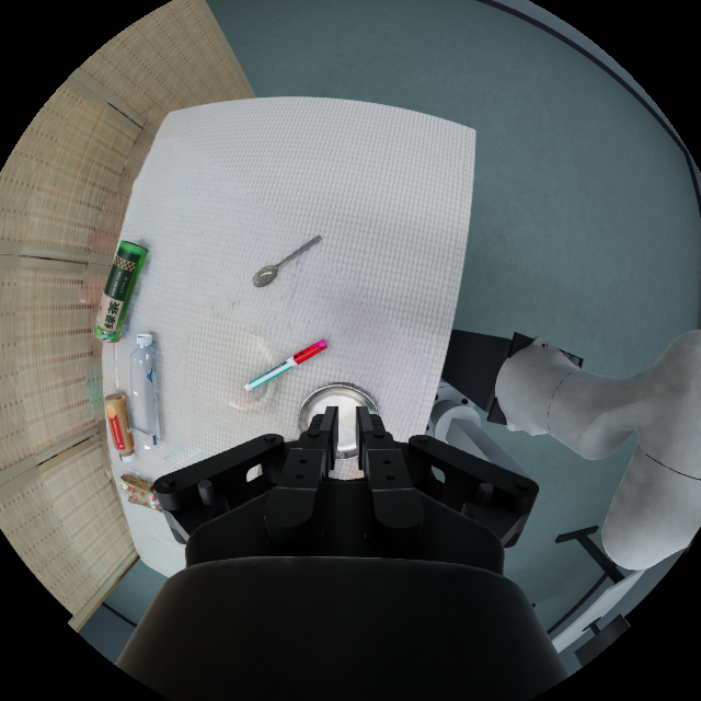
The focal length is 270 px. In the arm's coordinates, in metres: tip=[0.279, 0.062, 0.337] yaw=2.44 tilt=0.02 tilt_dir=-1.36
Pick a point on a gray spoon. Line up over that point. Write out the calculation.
Gray spoon: at (268, 274)
Where the gripper would land: (352, 354)
Gap right in the image ≈ -0.137 m
Gap up in the image ≈ 0.131 m
Image right, in the arm's axes = (cos(yaw), sin(yaw)) = (cos(2.44), sin(2.44)) = (-0.764, 0.645)
Image up, in the arm's axes = (-sin(yaw), cos(yaw)) = (-0.645, -0.764)
Move = gap right × image right + gap up × image up = -0.137 × (-0.764, 0.645) + 0.131 × (-0.645, -0.764) = (0.020, -0.188) m
Goal = tip + move = (0.279, 0.062) + (0.020, -0.188) = (0.299, -0.126) m
Distance to move = √(0.020² + (-0.188)²) = 0.189 m
Lined up before moving (within 0.02 m)? 0.189 ≥ 0.02, so no
